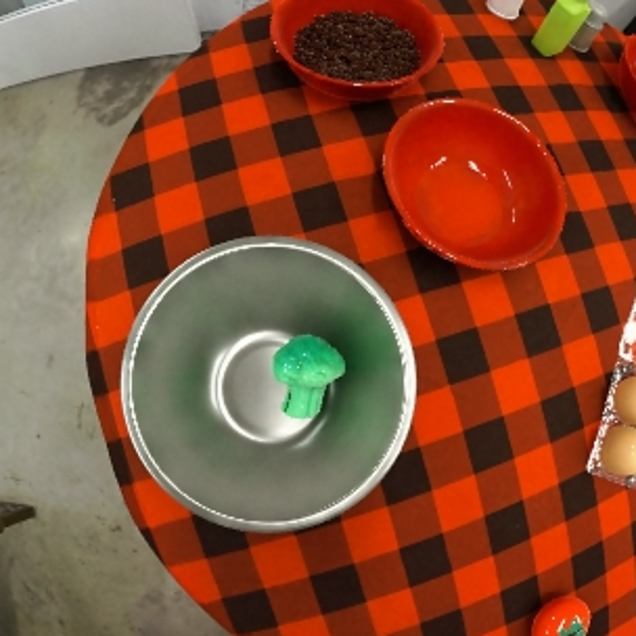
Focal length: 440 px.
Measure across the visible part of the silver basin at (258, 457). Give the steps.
Actual size ≈ 19.7 cm
Edges: (268, 236), (268, 532)
Size in pixels = 532 − 236 = 296 px
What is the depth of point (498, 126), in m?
0.334
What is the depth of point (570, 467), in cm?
36.0
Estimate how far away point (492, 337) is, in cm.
36.5
